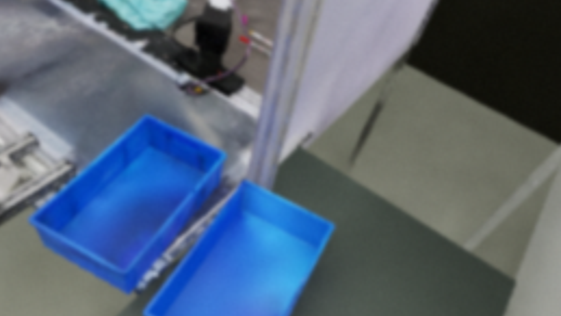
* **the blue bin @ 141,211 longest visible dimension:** 13.3 inches
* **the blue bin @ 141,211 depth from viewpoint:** 33.9 inches
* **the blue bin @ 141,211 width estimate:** 8.2 inches
